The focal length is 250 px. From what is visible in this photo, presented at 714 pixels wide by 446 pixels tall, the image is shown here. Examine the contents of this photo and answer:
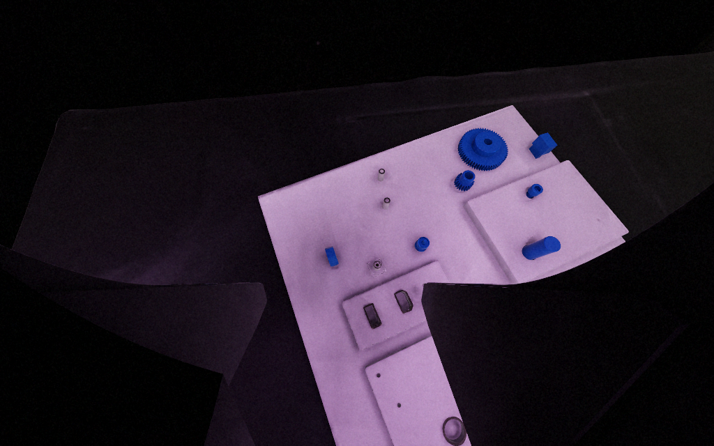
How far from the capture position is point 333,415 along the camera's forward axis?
24.0cm

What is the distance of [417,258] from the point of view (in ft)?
0.961

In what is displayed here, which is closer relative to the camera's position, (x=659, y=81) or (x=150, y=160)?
(x=150, y=160)

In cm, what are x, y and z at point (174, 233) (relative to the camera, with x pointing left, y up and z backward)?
(22.3, -1.3, -31.1)

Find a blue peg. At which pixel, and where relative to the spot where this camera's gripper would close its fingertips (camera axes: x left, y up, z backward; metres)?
(533,250), offset (-0.190, 0.003, -0.145)

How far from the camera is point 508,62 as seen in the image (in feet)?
3.021

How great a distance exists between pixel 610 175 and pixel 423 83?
0.284 m

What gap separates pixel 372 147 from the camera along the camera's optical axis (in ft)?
1.167

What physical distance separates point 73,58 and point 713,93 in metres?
1.233

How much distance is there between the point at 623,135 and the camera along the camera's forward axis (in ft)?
1.188

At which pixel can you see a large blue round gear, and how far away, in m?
[491,154], 0.324 m

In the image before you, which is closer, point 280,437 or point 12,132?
point 280,437

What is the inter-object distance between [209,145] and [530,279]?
443 millimetres

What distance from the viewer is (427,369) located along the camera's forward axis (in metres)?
0.246

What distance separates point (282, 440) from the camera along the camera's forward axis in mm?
239

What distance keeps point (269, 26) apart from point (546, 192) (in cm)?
71.9

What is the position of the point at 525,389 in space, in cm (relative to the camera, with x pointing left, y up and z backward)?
(-3.3, -3.3, -5.1)

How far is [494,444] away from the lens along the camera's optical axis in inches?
2.45

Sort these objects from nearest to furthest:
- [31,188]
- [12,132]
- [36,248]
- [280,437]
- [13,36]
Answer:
[280,437] → [36,248] → [13,36] → [12,132] → [31,188]
